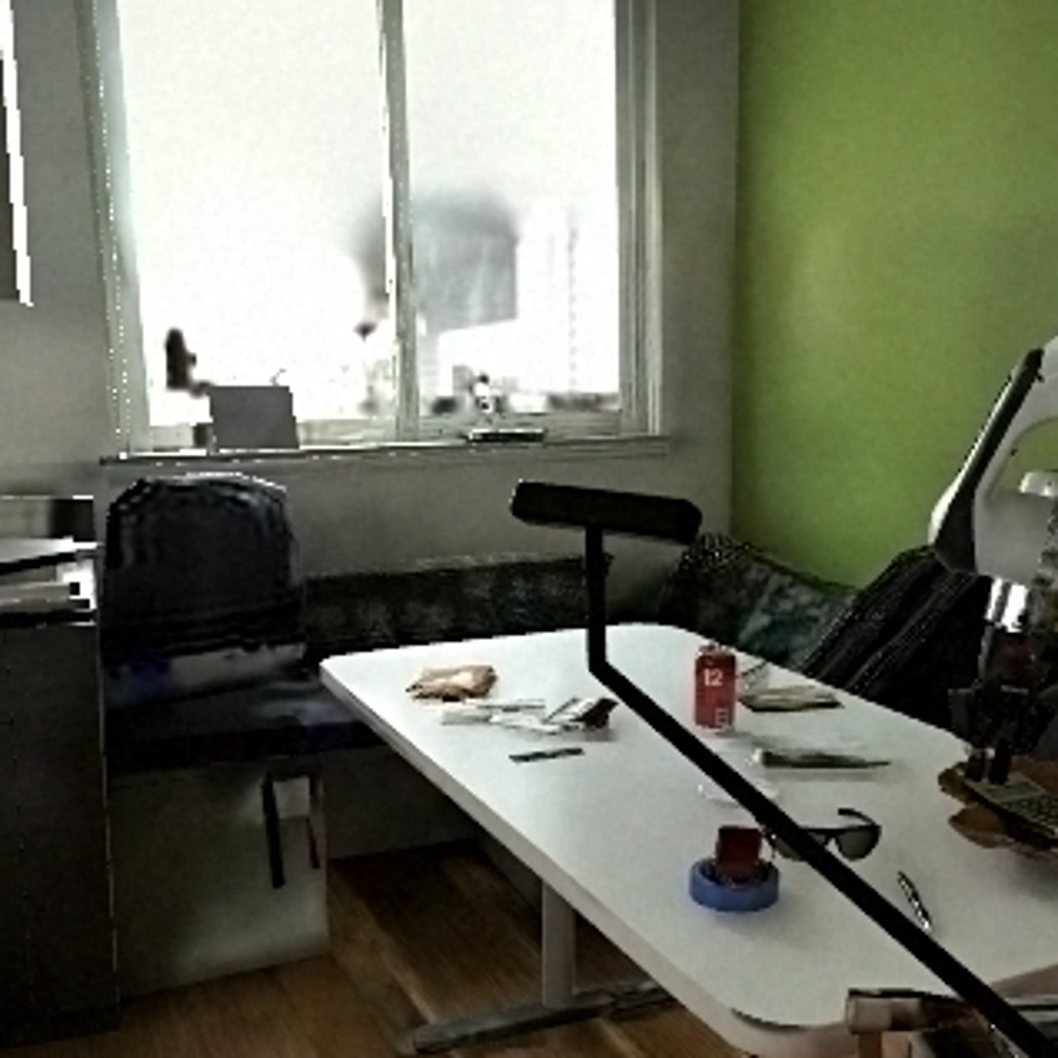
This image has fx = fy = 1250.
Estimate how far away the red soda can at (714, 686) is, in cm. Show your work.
Real size ≈ 12.8 cm
Endpoints: (712, 728), (717, 645)
Size in the image = √((717 - 712)² + (728 - 645)²) = 83 px
Depth = focal length · real size / size in the image = 1250 · 12.8 / 83 = 192.8 cm
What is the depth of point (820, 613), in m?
2.879
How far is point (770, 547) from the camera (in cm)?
339.4
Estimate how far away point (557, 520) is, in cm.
103.2
